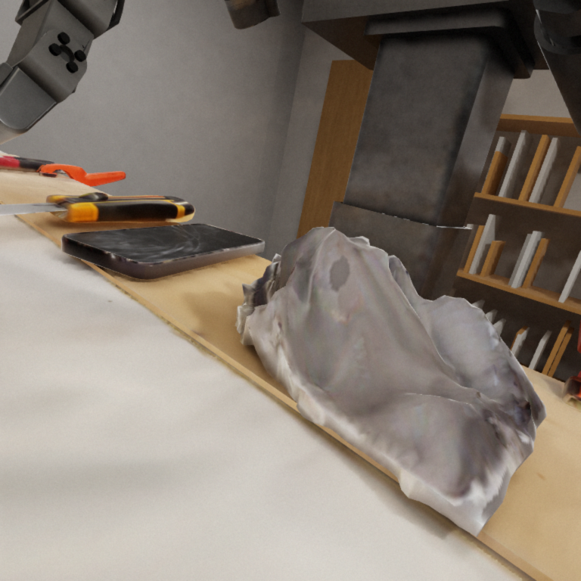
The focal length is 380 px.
Which sits closer to the camera, the grey rag or the yellow black utility knife, in this frame? Use a full sentence.
Comparing the grey rag with the yellow black utility knife, the nearer to the camera is the grey rag.
I'd like to know the distance between the yellow black utility knife at (178, 208) and the black phone at (215, 247). (in centimeters) No need to be exact. Use a full sentence.
The distance separating the yellow black utility knife at (178, 208) and the black phone at (215, 247) is roughly 14 centimeters.
What is the longest dimension of the grey rag in centimeters? No need to be exact. Use a full sentence.
The estimated length of the grey rag is 13 centimeters.
What distance is the orange spring clamp at (100, 177) from the camera at in centimeters? No need to be exact. Use a full sentence.
By my estimate, the orange spring clamp at (100, 177) is 63 centimeters from the camera.
